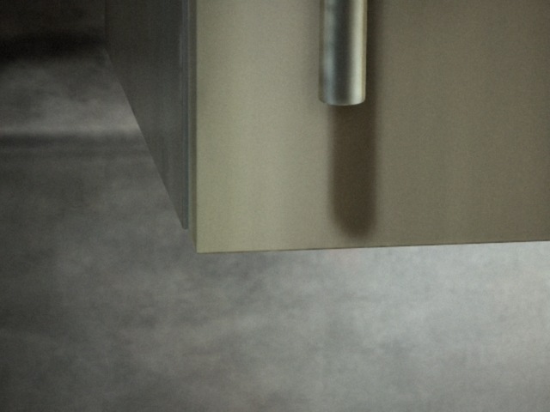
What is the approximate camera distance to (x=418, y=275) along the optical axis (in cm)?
90.1

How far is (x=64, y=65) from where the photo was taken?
2.805ft

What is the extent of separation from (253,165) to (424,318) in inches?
13.14

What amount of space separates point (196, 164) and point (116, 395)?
328mm

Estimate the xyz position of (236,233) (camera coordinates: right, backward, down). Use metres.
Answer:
(-0.010, -0.589, 0.007)

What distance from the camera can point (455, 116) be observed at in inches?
23.23

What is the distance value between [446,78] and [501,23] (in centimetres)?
2.1

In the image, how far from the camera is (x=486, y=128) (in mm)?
592

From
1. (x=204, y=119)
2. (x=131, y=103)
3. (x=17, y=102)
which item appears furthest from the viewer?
(x=17, y=102)

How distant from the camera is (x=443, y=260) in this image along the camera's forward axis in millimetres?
900

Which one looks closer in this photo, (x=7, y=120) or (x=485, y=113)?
(x=485, y=113)

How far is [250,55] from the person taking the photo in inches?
22.70

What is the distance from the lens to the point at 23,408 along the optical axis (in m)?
0.891

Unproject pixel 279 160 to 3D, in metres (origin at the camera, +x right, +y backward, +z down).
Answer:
(0.001, -0.585, -0.012)

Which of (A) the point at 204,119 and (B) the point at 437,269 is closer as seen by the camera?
(A) the point at 204,119

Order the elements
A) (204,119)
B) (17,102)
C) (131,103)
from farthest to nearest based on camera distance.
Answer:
(17,102) > (131,103) > (204,119)

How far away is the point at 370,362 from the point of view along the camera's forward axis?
90.8 centimetres

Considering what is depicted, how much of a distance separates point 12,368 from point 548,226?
34.2 centimetres

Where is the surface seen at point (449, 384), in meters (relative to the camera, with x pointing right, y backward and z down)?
(0.073, -0.916, 0.076)

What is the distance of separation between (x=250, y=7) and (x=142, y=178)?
1.001ft

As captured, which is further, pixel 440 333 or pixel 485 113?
pixel 440 333

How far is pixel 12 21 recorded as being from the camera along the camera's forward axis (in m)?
0.847
